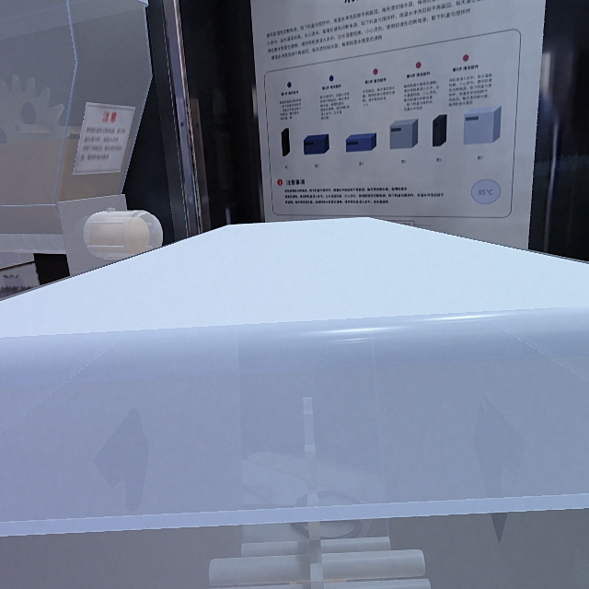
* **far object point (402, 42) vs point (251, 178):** Point (251, 178).
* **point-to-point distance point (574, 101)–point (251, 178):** 9.6 inches.
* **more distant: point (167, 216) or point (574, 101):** Point (167, 216).
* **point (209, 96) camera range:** 16.3 inches.
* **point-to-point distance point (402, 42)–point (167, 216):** 8.9 inches.
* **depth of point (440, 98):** 13.1 inches.
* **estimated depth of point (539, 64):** 11.7 inches.
